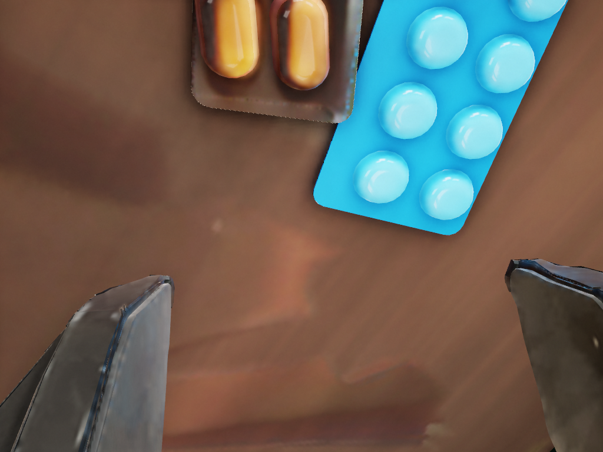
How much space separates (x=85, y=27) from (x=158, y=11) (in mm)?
15

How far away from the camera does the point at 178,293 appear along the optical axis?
0.17 meters

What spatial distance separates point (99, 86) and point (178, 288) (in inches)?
2.14

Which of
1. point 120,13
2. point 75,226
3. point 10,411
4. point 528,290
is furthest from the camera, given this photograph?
point 75,226

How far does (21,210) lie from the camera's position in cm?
15.1

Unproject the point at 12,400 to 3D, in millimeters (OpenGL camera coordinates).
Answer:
(-32, -20, -74)

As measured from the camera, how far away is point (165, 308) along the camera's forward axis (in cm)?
10.0

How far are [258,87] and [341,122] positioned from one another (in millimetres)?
22

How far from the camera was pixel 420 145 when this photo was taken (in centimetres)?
15.6

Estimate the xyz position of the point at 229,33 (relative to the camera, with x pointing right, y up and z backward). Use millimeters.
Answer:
(-14, 38, -131)

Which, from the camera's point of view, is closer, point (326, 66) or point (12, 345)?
point (326, 66)

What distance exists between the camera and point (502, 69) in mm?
146

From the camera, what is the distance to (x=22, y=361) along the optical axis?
170 mm

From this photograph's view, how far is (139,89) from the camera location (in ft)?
0.47

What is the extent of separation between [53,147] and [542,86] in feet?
0.38

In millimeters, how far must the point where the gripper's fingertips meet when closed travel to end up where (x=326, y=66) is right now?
49

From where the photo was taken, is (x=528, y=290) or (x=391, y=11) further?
(x=391, y=11)

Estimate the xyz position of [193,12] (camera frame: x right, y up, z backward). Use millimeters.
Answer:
(-22, 43, -133)

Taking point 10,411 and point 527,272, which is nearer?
point 10,411

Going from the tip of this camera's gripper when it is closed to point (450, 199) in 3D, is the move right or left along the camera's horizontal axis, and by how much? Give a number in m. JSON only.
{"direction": "right", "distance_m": 0.030}

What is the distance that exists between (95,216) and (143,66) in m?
0.04

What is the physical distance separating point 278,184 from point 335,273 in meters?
0.03

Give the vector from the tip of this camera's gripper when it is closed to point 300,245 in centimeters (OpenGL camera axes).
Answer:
(-0.7, 0.4, -5.6)

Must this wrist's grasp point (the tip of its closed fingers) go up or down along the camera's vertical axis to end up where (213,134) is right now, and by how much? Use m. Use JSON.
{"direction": "up", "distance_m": 0.029}

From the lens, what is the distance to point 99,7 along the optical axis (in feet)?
0.44

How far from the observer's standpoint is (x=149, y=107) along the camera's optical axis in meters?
0.14

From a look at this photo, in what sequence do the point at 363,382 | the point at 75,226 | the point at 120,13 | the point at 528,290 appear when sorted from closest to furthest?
1. the point at 528,290
2. the point at 120,13
3. the point at 75,226
4. the point at 363,382
